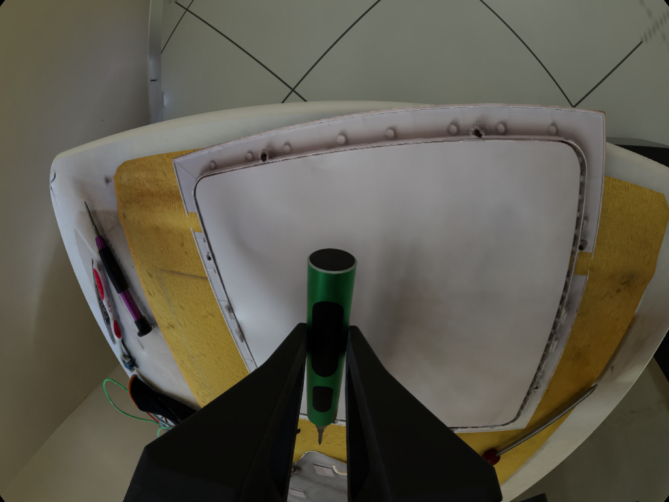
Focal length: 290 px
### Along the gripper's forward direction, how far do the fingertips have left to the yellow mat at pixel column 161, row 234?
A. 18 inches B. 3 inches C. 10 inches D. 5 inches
B

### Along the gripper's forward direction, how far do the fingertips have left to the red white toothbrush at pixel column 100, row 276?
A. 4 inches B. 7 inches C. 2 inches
A

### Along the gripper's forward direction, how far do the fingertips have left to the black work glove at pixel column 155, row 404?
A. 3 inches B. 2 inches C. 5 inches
A

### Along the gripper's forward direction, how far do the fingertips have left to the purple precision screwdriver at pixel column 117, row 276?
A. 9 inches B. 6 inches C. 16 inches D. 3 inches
D

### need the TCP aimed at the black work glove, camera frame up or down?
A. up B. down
B

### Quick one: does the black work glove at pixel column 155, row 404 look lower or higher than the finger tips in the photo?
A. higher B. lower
B

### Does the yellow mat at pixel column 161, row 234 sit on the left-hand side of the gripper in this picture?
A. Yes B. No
A

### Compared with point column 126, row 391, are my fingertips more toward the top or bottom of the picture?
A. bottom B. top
B

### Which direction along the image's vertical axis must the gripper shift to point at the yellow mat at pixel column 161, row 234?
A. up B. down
A

